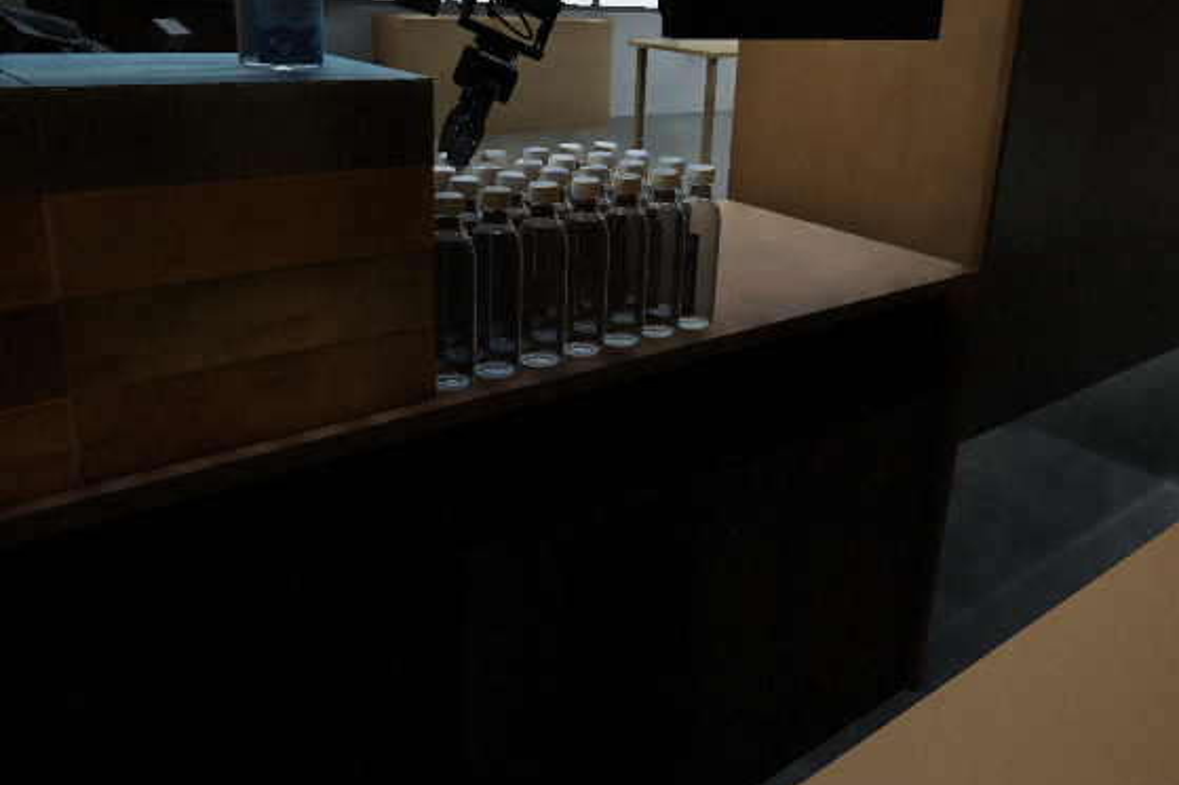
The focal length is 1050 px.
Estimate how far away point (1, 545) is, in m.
0.814
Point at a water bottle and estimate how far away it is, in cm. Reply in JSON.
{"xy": [494, 269], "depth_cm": 109.2}
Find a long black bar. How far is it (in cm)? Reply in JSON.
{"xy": [747, 1], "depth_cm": 121.1}
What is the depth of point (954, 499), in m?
2.703
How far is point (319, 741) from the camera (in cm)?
109.3
